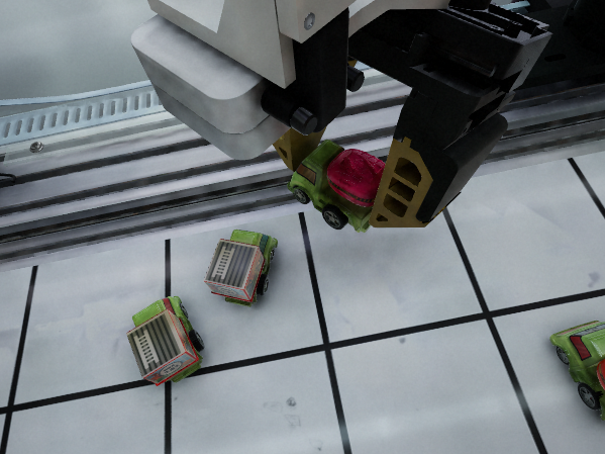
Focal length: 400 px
(1) How far into the scene is the green toy truck near (x=340, y=202), counting from the camera?
A) 7.7 in
B) 4.8 in
C) 12.5 in
Solution: A)
(2) What's farther from the viewpoint: point (x=265, y=68) or point (x=100, y=292)?
A) point (x=265, y=68)
B) point (x=100, y=292)
Solution: B)
(3) distance from camera to point (x=457, y=116)?
A) 4.7 in
B) 2.1 in
C) 1.4 in
D) 3.1 in
Solution: A)
(4) Point (x=243, y=429) or point (x=582, y=93), which one's closer?
A) point (x=582, y=93)
B) point (x=243, y=429)
Solution: B)
(5) what depth is point (x=486, y=289) at
A) 14.0 in
B) 9.8 in
C) 6.9 in
D) 20.1 in
Solution: B)
(6) distance camera point (x=555, y=353)
A) 14.4 in
B) 9.0 in
C) 5.6 in
Solution: B)
(7) What is the Euclidean distance between point (x=555, y=353) and the green toy truck near (x=340, y=202)?
A) 6.1 in
B) 14.4 in
C) 9.4 in
D) 22.1 in
Solution: A)
(8) I'm wondering how far point (x=457, y=116) is from point (x=100, y=292).
A) 2.8 in
B) 19.1 in
C) 10.1 in
D) 5.3 in
Solution: C)
